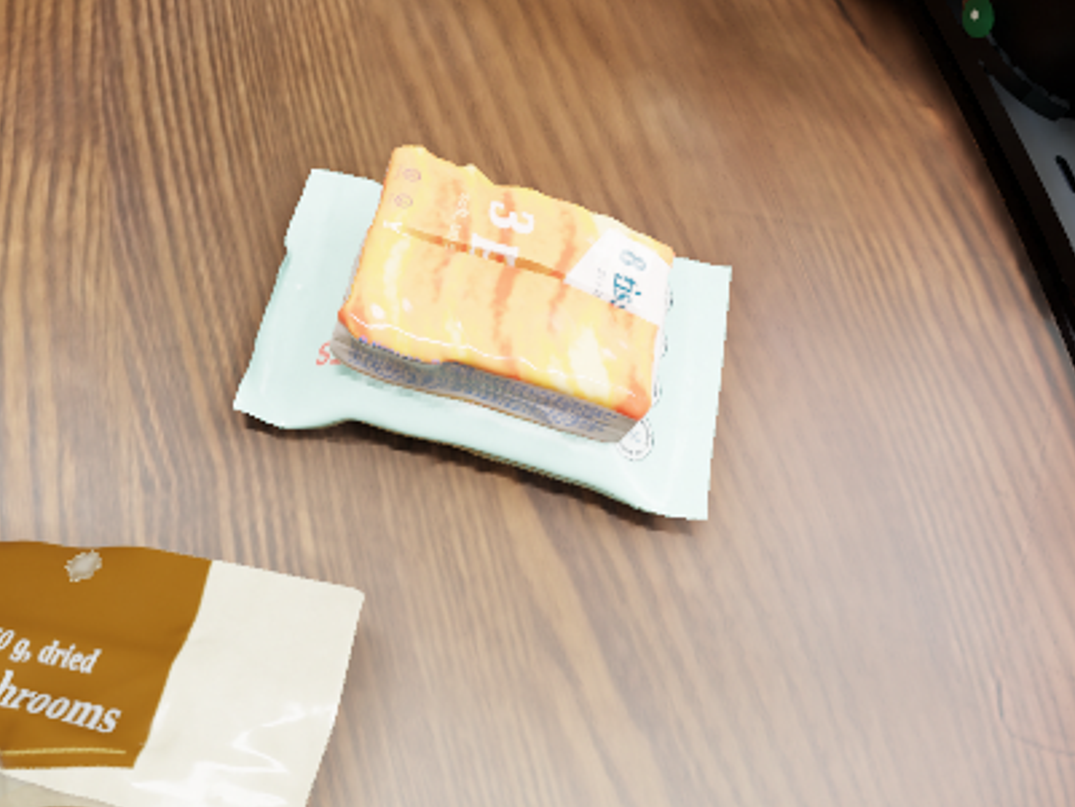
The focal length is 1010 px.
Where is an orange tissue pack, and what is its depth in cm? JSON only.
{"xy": [483, 250], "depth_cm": 22.6}
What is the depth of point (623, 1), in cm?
32.1
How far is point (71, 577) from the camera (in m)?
0.209
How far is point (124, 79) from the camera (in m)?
0.268
